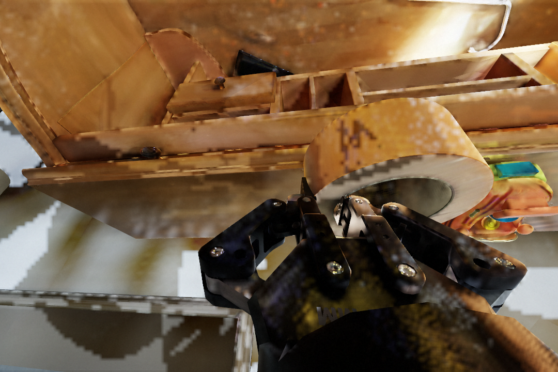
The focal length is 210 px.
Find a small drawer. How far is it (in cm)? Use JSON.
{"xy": [190, 97], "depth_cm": 39.8}
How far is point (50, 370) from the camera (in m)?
0.368
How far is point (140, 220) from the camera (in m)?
0.389
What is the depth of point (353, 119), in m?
0.133
